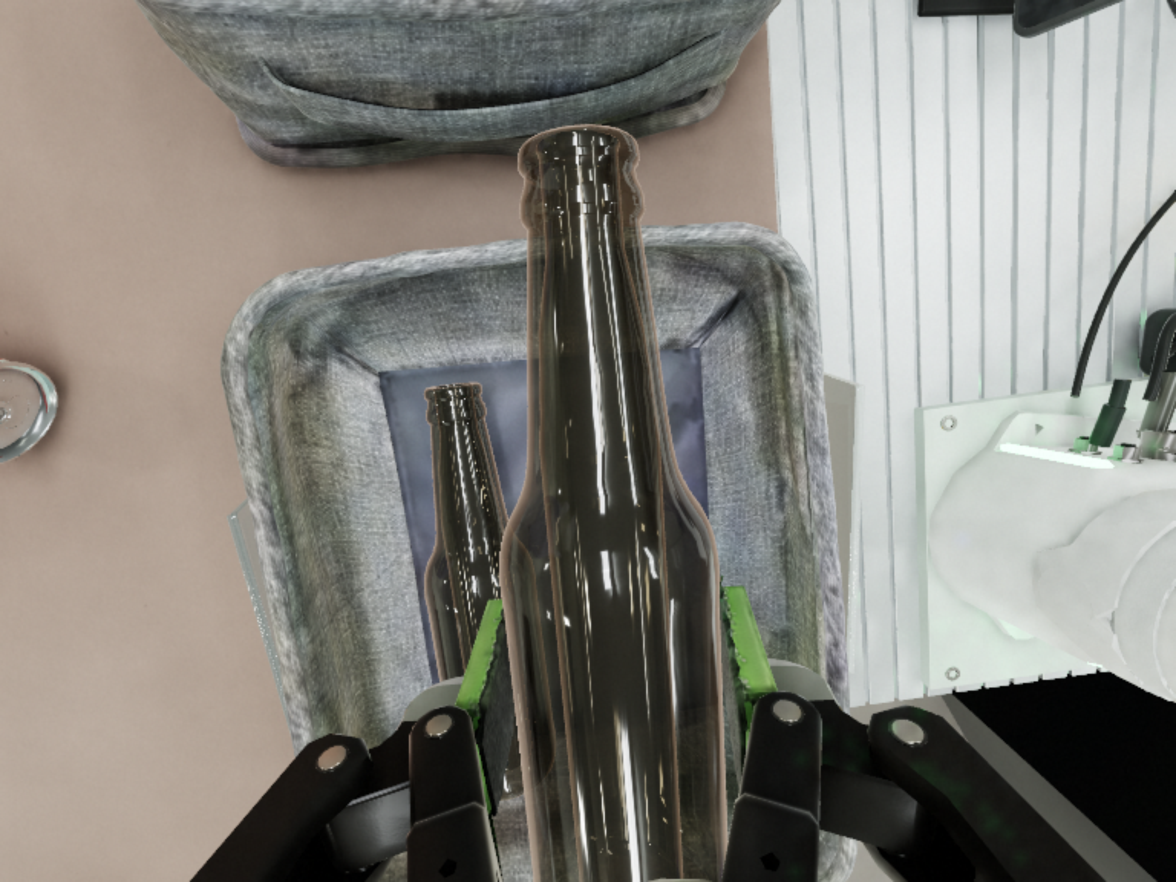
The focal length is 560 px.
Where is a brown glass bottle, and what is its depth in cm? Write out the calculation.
Pixel: (650, 746)
Edge pixels: (514, 507), (697, 501)
Size in the image = √((697 - 514)² + (507 - 501)²) = 183 px
Real size ≈ 4.1 cm
Distance from the camera = focal length × real size / size in the image = 560 × 4.1 / 183 = 12.5 cm
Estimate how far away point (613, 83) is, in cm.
20.4
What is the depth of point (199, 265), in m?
0.27
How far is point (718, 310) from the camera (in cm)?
26.8
